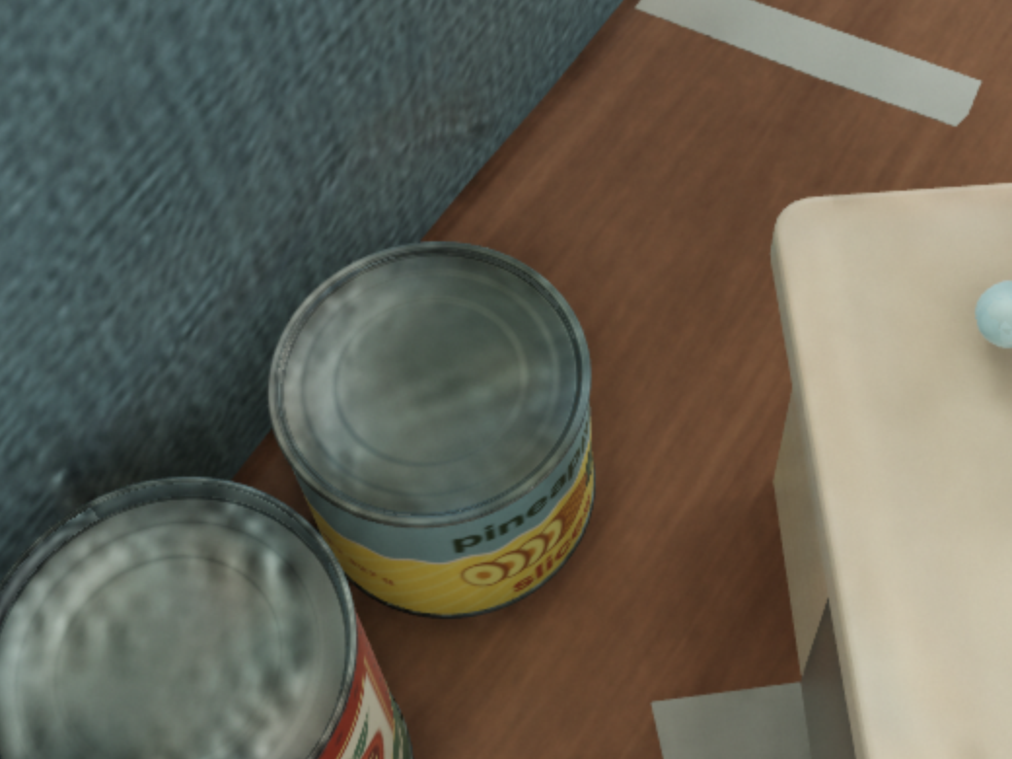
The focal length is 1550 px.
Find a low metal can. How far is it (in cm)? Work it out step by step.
Pixel: (384, 355)
Edge pixels: (423, 241), (438, 618)
Span in the image = sqrt((438 - 423)^2 + (618 - 241)^2) = 377 px
Real span: about 8.1 cm
Depth = focal length * real span / span in the image = 1550 * 8.1 / 377 = 33.3 cm
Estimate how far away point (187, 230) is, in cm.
29.7
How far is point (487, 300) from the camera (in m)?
0.32
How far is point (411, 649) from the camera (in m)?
0.34
